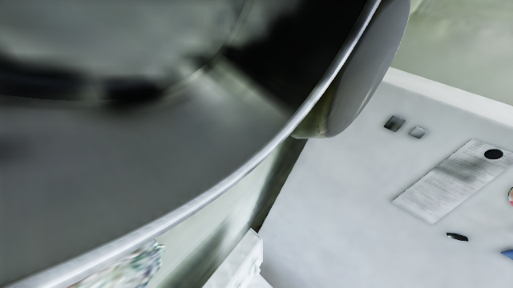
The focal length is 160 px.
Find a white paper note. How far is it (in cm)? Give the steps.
Position in the image: (450, 192)
Opposite edges: (440, 163), (467, 197)
Apparent size = sqrt((467 - 440)**2 + (197 - 163)**2) = 43 px
Actual size ~ 9.3 cm
Distance = focal length * actual size / apparent size = 160 * 9.3 / 43 = 34.6 cm
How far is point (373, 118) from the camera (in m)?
0.408
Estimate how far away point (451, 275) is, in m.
0.444
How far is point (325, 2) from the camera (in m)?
0.087
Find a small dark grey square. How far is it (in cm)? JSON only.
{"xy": [397, 123], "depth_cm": 37.9}
